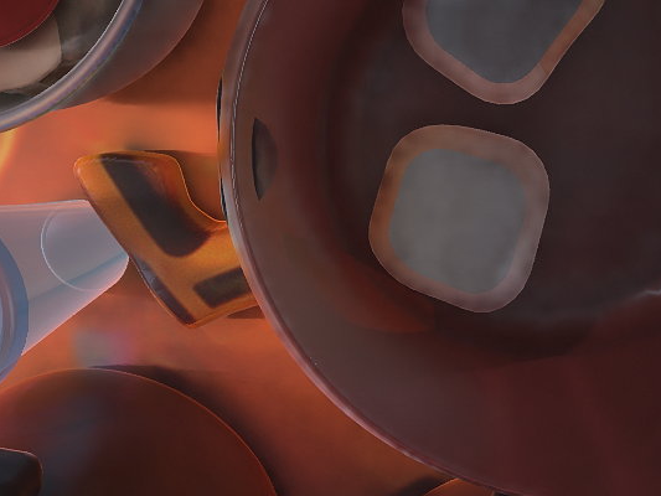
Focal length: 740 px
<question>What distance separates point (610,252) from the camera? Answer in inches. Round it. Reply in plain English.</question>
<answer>From the viewpoint of this photo, point (610,252) is 15 inches away.</answer>
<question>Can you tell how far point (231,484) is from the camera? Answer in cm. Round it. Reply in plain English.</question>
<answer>Looking through the camera, point (231,484) is about 42 centimeters away.</answer>
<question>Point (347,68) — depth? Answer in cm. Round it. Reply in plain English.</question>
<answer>Measured from the camera, point (347,68) is 38 centimeters away.</answer>
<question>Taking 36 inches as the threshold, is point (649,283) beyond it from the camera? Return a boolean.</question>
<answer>false</answer>
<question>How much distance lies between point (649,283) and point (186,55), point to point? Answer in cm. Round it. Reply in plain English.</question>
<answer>Measured in 3D, the distance from point (649,283) to point (186,55) is 29 centimeters.</answer>
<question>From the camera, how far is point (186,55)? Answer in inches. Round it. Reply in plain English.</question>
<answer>The depth of point (186,55) is 17 inches.</answer>
